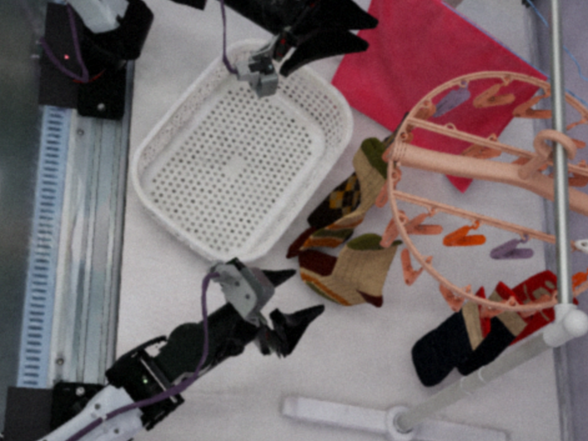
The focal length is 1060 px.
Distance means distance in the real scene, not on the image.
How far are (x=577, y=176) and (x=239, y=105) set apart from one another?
552mm

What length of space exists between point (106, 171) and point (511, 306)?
2.122 ft

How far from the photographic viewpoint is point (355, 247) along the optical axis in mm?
1425

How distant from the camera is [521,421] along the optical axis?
1.66 metres

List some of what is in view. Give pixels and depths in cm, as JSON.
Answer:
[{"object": "clothes rack", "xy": [393, 425], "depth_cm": 157.5}, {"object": "pink clip hanger", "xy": [423, 159], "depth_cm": 135.0}, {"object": "white perforated basket", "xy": [318, 153], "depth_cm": 171.9}, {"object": "dark navy sock", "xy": [465, 329], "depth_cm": 145.7}]

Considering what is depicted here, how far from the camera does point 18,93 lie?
5.257 feet

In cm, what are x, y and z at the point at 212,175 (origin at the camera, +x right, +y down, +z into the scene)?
(-12.6, -7.0, 165.0)

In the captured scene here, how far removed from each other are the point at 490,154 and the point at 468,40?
0.20m

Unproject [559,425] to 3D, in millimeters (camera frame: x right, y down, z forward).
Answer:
(430, 331, 1700)

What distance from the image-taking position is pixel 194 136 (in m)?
1.66

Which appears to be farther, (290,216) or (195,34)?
(195,34)

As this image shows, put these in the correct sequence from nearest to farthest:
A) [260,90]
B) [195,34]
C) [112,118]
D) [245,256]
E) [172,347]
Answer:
[172,347] → [260,90] → [245,256] → [112,118] → [195,34]

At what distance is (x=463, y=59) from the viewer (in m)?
1.58

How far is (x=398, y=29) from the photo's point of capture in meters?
1.63

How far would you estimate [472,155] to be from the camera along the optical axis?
144.0 centimetres

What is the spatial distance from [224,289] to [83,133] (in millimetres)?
490

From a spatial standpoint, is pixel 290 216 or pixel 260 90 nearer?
pixel 260 90

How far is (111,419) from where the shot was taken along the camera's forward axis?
1192 millimetres
